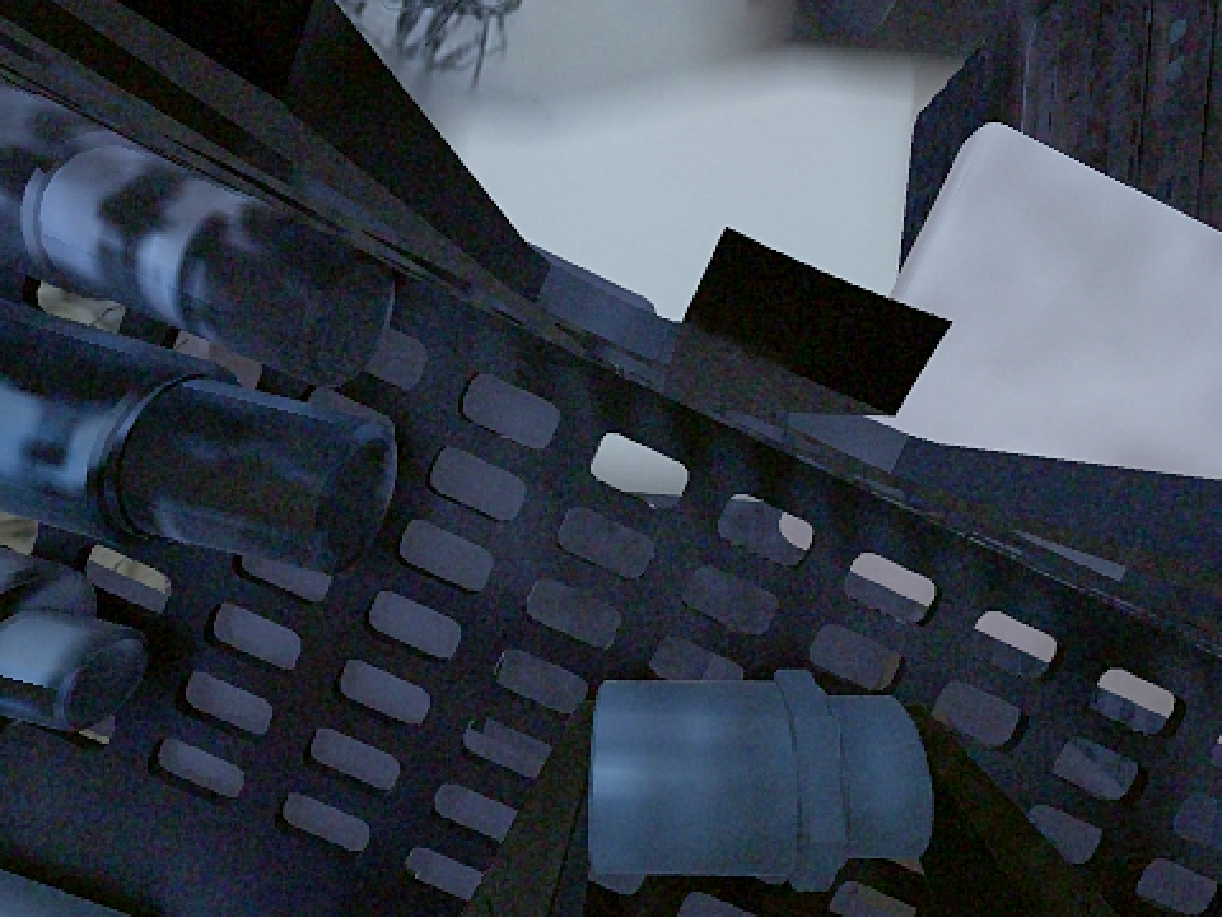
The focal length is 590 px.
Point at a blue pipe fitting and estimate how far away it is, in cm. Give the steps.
Position in the image: (721, 750)
Edge pixels: (588, 780), (931, 780)
Apparent size = 931 - 588 = 343 px
True size: about 5.6 cm
Distance = focal length * true size / apparent size = 590 * 5.6 / 343 = 9.6 cm
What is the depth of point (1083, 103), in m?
0.354
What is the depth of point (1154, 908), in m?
0.127
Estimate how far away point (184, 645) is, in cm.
12.2
